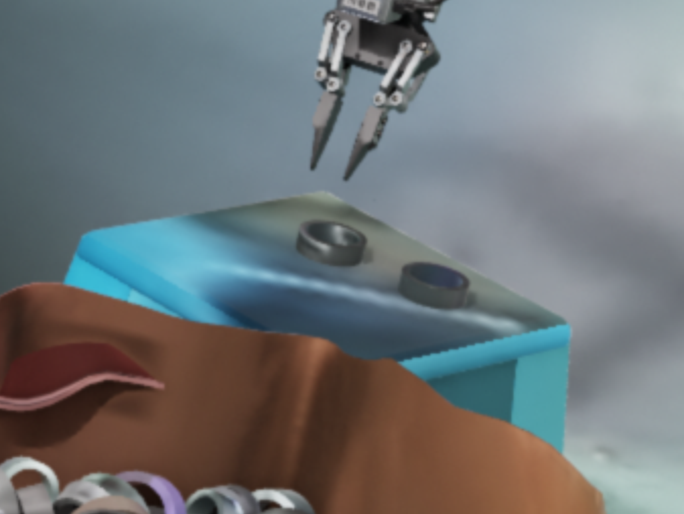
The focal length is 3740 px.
What's the distance to the grey metal ring seen at column 348, row 252 from the camera position?
Options: 2.84 meters | 2.00 meters | 1.41 meters
2.84 meters

Check the photo: how much farther is the point at column 281, row 313 than the point at column 116, row 307?
Options: 1.41 meters | 0.66 meters
0.66 meters

What is the depth value of the point at column 512, row 464?
Options: 0.86 meters | 1.98 meters | 0.56 meters | 1.30 meters
1.98 meters

Depth-wise, how much farther is the point at column 327, row 228 than the point at column 139, row 456?
Options: 1.49 meters | 2.85 meters | 5.46 meters | 0.78 meters
0.78 meters

What is the distance between the camera and the point at column 90, row 374?
Options: 2.08 meters | 9.57 meters | 20.56 meters | 4.46 meters
2.08 meters

What's the distance from my viewpoint to the point at column 149, row 403?
Options: 0.47 meters | 2.09 meters | 0.99 meters
2.09 meters

